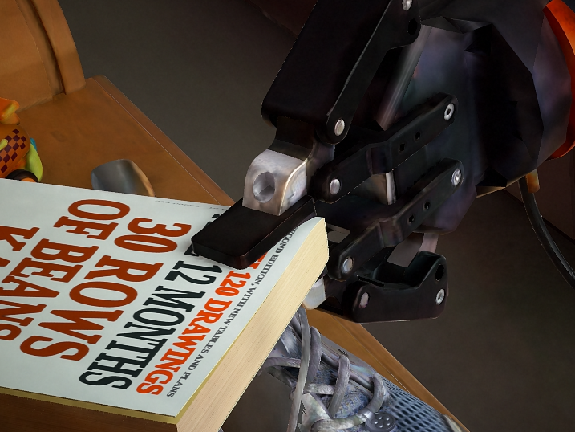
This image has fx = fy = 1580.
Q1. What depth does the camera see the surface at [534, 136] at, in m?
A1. 0.540

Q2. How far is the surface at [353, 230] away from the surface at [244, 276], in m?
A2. 0.058

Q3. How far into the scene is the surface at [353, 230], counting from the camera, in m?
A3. 0.511

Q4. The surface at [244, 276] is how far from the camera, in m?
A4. 0.465

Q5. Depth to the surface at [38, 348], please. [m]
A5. 0.444

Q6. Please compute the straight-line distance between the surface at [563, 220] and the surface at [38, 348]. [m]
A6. 1.765

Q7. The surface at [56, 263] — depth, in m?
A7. 0.483

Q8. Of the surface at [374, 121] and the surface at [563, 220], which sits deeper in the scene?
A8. surface at [563, 220]

